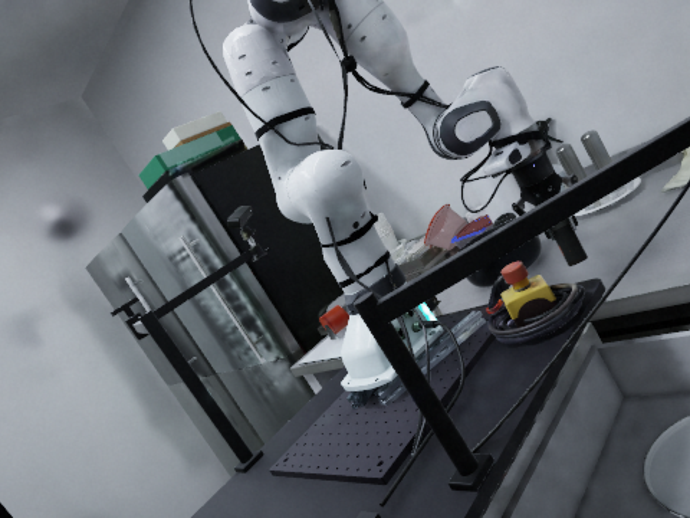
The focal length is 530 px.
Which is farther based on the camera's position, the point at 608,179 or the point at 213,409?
the point at 213,409

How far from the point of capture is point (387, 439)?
79.3cm

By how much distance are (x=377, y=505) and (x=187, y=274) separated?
5.389 ft

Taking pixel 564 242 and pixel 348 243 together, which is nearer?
pixel 348 243

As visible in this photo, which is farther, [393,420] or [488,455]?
[393,420]

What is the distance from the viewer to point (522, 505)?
773 mm

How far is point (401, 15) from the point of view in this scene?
1.869 m

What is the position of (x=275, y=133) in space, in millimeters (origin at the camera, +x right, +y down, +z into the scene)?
(-117, -214, 920)

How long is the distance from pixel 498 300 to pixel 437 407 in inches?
18.75

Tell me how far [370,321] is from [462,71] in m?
1.485

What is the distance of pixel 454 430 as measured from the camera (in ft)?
1.976

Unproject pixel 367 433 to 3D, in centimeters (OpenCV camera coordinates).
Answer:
(3.6, 27.8, 84.8)

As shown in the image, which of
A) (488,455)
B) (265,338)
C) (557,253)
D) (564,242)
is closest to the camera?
(488,455)

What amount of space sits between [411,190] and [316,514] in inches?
64.70

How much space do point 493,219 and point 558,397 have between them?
2.945 feet

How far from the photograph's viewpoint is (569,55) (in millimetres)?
1572

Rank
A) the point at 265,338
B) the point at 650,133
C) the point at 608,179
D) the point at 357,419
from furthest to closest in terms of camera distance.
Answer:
the point at 265,338 → the point at 650,133 → the point at 357,419 → the point at 608,179

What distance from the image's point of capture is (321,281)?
85.61 inches

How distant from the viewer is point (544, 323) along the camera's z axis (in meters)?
0.807

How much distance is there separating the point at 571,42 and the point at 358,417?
1.300 meters

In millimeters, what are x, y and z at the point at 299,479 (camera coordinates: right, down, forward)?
(-72, 356, 869)

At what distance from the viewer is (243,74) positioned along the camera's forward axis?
90.9cm

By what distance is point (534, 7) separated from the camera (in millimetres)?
1575
